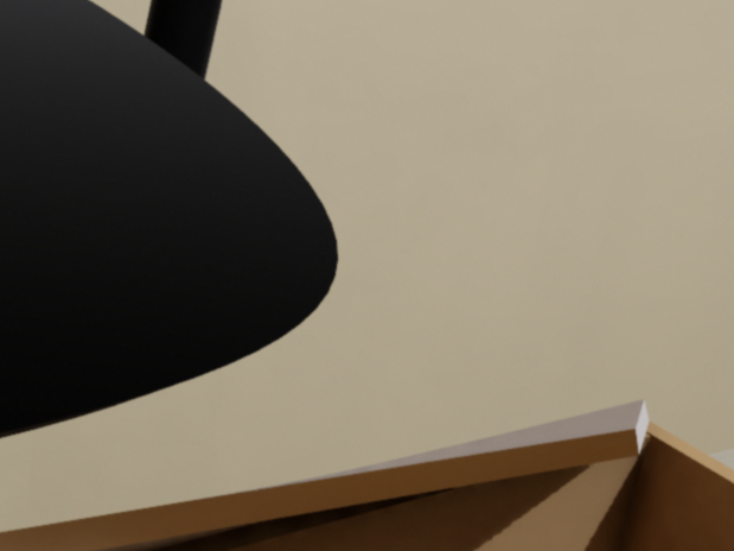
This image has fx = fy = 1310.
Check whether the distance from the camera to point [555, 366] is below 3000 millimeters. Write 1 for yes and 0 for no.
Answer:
1
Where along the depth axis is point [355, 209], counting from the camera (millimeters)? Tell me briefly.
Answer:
Looks like 1065 millimeters.
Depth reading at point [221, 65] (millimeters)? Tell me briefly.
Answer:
Approximately 934 millimeters.
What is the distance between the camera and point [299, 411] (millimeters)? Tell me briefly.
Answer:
Maybe 1119 millimeters.
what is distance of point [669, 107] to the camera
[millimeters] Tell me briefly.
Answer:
1239 millimeters, roughly.
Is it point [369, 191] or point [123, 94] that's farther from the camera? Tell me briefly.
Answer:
Looks like point [369, 191].
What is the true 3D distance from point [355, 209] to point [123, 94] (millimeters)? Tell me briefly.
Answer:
They're about 792 millimeters apart.
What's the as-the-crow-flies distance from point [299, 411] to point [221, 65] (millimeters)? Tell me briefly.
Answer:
Just about 326 millimeters.
